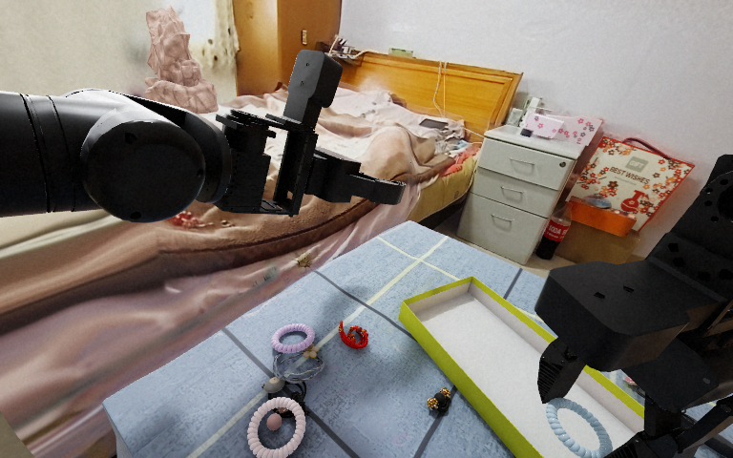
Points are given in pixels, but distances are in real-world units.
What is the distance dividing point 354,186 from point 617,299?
10.65 inches

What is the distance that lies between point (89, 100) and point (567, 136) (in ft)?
5.968

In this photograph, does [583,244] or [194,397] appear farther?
[583,244]

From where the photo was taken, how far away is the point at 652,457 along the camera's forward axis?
218mm

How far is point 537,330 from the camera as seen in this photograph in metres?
0.436

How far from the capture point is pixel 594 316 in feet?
0.470

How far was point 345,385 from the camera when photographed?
357 millimetres

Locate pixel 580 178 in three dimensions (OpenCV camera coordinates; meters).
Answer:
(1.118, -0.261, 1.597)

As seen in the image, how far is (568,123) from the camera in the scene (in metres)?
1.509

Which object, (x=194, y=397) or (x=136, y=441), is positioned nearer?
(x=136, y=441)

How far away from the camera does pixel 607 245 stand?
1570 millimetres

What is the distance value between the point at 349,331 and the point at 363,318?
3.9 cm

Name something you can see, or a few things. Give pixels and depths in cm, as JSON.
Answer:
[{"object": "purple spiral hair tie", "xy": [279, 332], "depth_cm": 39.7}, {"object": "drink bottle", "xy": [558, 218], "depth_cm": 155.8}, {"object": "gift bag", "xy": [617, 166], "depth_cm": 149.0}, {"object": "pink spiral hair tie", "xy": [300, 422], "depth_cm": 30.1}, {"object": "blue spiral hair tie", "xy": [554, 405], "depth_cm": 29.5}, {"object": "orange box", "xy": [586, 206], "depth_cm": 154.6}]

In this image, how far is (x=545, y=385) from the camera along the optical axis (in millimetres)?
301

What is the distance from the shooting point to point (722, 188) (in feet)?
0.512

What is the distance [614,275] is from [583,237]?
177.0 centimetres

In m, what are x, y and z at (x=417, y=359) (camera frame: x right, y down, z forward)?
(0.067, 0.170, 0.400)

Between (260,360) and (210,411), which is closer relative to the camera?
(210,411)
